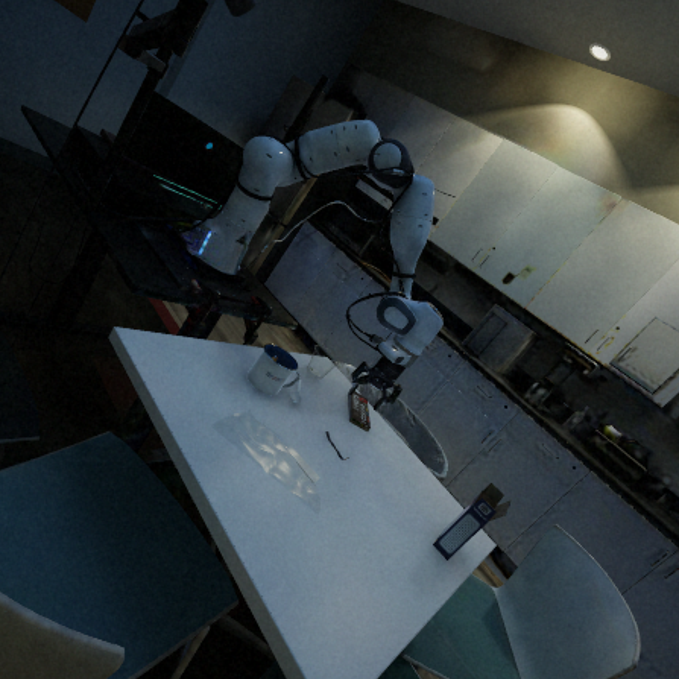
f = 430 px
[request] How much more distant from the viewpoint is the brown candy box @ column 360, row 406 than the white cup @ column 269, row 372? Answer in cm. Answer in JSON.
[reply] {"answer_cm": 26.7}
[request] Does the chair @ column 567, row 597 sit beyond the 300 cm mark from the camera? Answer in JSON.
[reply] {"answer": false}
[request] Find the real distance, not the image one, between the brown candy box @ column 360, row 406 and the chair @ column 567, row 597. Answer in cm. Answer in JSON.
[reply] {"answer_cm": 83.0}
[request] Depth reading at the thin translucent sheet @ column 283, row 461? Answer in cm. Answer in JSON.
[reply] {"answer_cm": 85.1}
[request] In the actual world, the dark blue open box @ column 483, row 514 is how far from the thin translucent sheet @ column 283, row 461? Answer in cm. Answer in JSON.
[reply] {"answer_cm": 43.2}
[request] What's the spatial distance between the spot at column 333, row 154 and the spot at column 464, row 526? Answer in cm. Answer in JSON.
[reply] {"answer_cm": 94.8}
[request] Compute the depth of the dark blue open box @ column 483, row 514 in camera coordinates. Answer in cm. Answer in JSON.
[reply] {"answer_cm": 89.3}
[request] Estimate the distance between the camera and the spot at column 148, row 263. Answer in cm. Answer in JSON.
[reply] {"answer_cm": 109.2}
